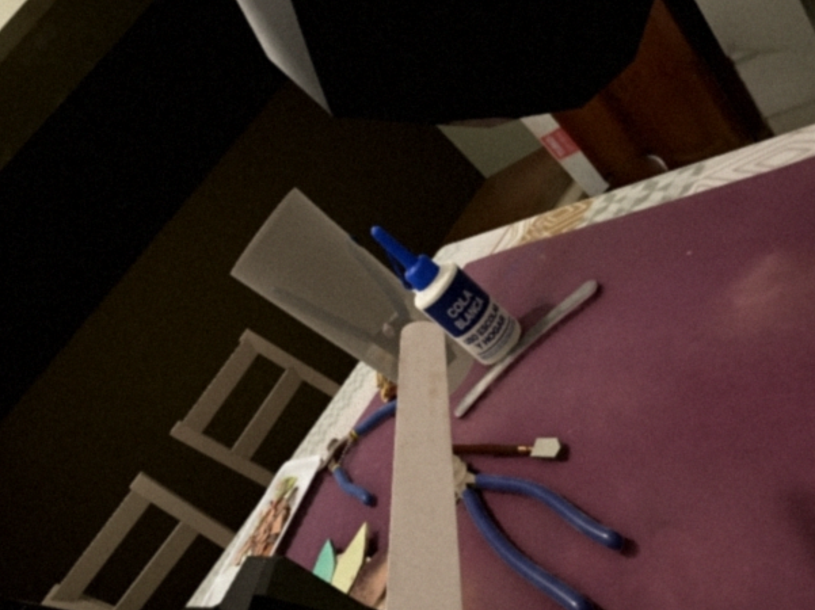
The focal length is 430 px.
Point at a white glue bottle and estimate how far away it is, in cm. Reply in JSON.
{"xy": [473, 307], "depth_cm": 40.8}
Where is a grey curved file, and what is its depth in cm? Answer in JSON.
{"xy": [564, 308], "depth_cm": 39.5}
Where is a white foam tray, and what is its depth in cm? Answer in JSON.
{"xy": [303, 471], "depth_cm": 70.4}
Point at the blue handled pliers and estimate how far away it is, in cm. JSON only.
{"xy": [533, 576], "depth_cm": 24.6}
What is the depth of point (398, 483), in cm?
13.6
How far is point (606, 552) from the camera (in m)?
0.237
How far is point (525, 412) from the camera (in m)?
0.360
